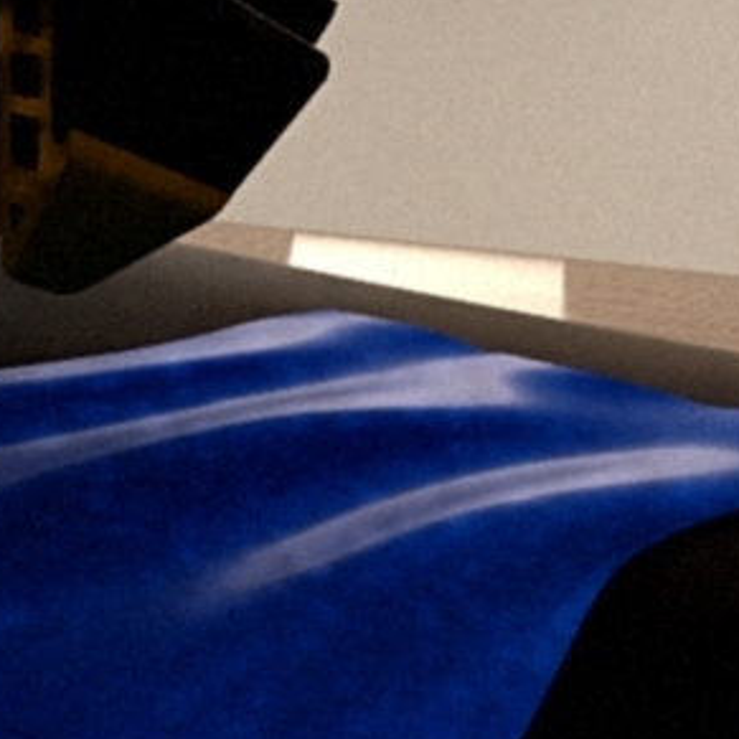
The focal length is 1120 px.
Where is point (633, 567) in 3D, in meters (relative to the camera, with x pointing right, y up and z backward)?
(0.041, -0.031, -0.175)

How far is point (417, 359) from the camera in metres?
0.296

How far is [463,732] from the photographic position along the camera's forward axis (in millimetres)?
123

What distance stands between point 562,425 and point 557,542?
74 millimetres

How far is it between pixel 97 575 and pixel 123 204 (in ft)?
0.236

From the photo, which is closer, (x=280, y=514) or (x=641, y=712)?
(x=641, y=712)

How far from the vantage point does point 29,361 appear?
26.6 cm

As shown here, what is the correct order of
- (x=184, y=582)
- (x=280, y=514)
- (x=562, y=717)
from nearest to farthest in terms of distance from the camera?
(x=562, y=717), (x=184, y=582), (x=280, y=514)

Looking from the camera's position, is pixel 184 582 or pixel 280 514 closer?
pixel 184 582

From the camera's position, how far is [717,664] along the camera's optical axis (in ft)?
0.478

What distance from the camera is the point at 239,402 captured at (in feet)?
0.781

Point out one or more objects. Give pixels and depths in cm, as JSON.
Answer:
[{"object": "blue cloth", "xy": [341, 539], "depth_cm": 17.0}]

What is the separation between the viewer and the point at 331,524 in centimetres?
17.8

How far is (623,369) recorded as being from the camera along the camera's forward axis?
0.320 m

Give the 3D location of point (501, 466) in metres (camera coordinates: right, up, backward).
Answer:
(0.025, -0.018, -0.214)

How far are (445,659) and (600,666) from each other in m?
0.022

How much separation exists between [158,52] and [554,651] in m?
0.118

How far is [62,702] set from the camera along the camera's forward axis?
0.419 ft
